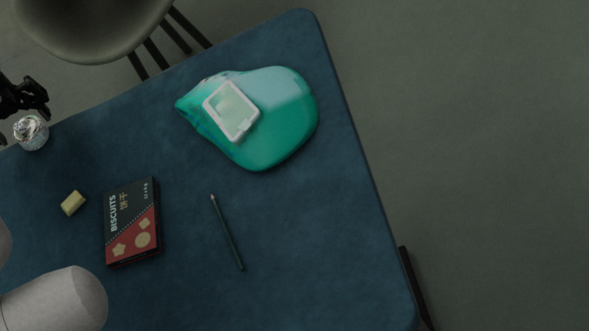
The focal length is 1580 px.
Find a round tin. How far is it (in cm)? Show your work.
Location: (39, 143)
Edge pixels: (25, 149), (47, 128)
Apparent size = √((47 - 25)² + (149 - 128)²) = 30 px
Physical size ≈ 5.6 cm
Depth = focal length · physical size / apparent size = 1580 · 5.6 / 30 = 294.9 cm
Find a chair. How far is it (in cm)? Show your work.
Location: (108, 21)
Edge pixels: (15, 19), (187, 19)
Apparent size = 187 - 15 = 172 px
Physical size ≈ 39.6 cm
Depth = focal length · physical size / apparent size = 1580 · 39.6 / 172 = 363.8 cm
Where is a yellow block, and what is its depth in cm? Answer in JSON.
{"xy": [75, 204], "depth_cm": 275.1}
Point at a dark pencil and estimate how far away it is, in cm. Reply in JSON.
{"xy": [238, 256], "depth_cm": 255.9}
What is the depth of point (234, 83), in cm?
272.2
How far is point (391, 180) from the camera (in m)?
3.419
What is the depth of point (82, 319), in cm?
215.3
